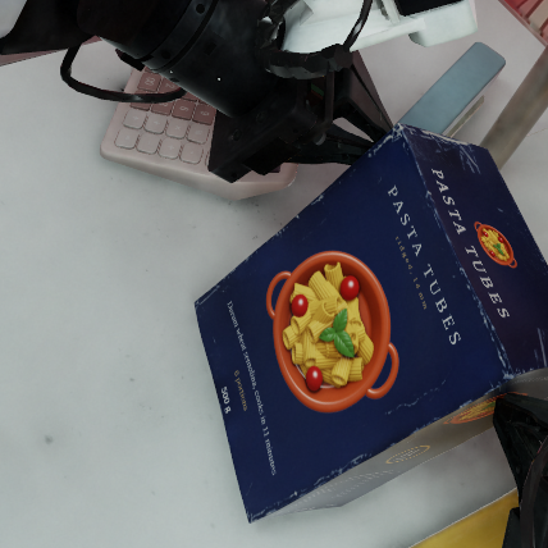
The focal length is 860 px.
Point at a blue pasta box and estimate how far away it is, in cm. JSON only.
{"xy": [342, 360], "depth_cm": 45.2}
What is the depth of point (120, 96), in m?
0.45
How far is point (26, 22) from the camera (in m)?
0.29
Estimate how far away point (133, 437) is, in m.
0.52
